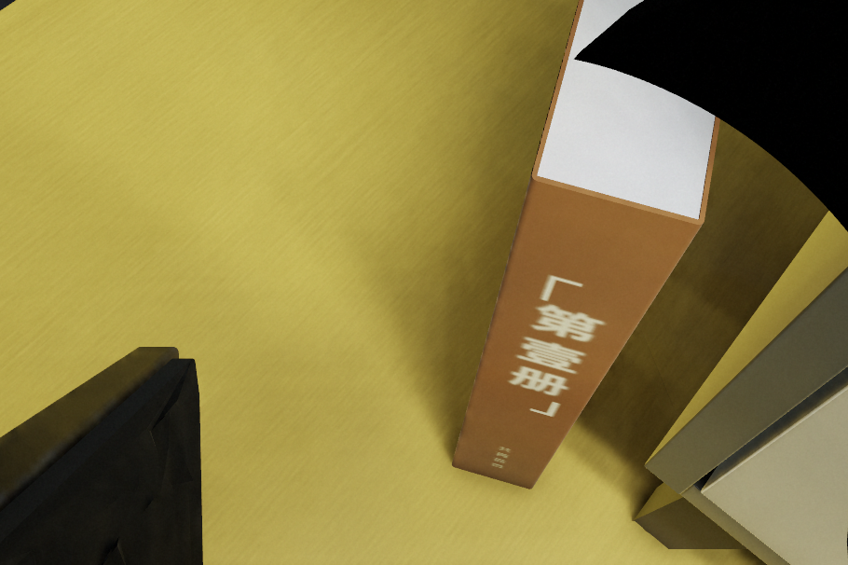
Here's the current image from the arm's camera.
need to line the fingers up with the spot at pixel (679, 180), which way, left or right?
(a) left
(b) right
(b)

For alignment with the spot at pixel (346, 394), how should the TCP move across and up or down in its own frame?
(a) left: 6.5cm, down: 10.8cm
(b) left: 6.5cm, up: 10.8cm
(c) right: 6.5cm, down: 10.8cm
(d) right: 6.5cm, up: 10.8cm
(a)

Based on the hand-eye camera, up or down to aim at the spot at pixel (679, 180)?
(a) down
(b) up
(b)

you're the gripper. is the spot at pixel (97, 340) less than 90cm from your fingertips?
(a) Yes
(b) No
(a)

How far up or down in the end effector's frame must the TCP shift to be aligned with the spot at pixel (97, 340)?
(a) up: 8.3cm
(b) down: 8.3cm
(b)

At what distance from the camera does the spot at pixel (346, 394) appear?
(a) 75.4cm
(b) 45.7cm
(b)

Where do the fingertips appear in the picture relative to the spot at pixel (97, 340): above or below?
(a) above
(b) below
(b)

